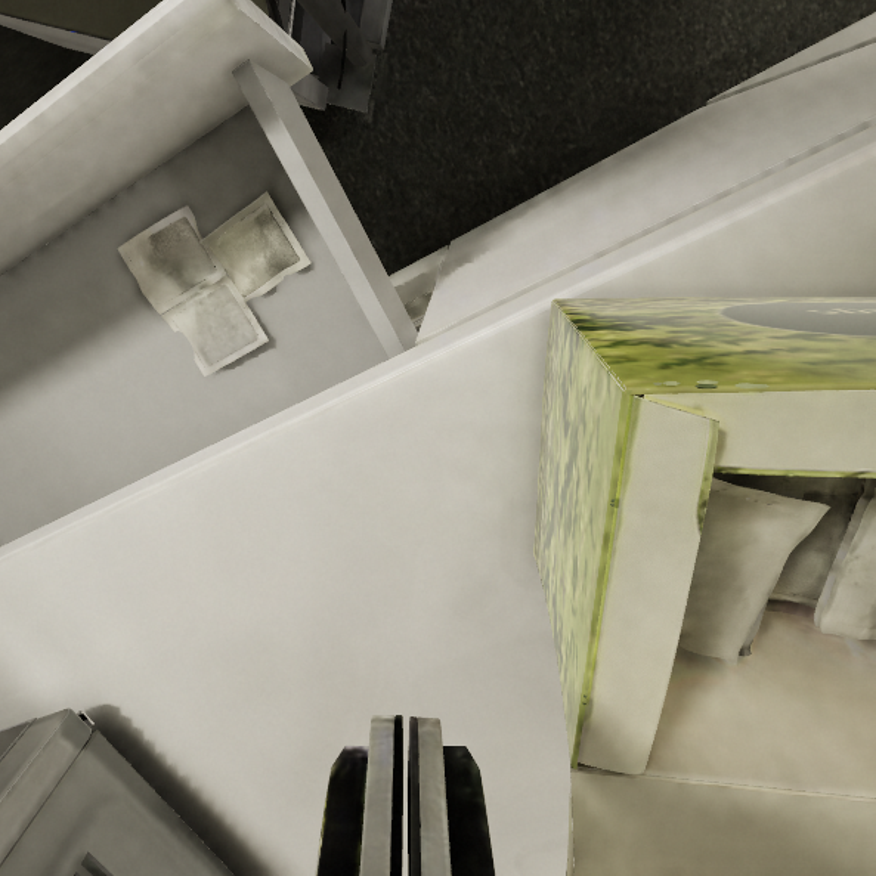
lateral gap from the gripper to the tea bag at (254,247) (centimetres): left 12
planar TCP move to point (777,244) (centimetres): right 15 and up 9
hand move to the double tea bag at (216,305) (centimetres): left 16, up 3 and forward 36
Cam view up-or-down from the gripper axis for the tea bag at (254,247): up
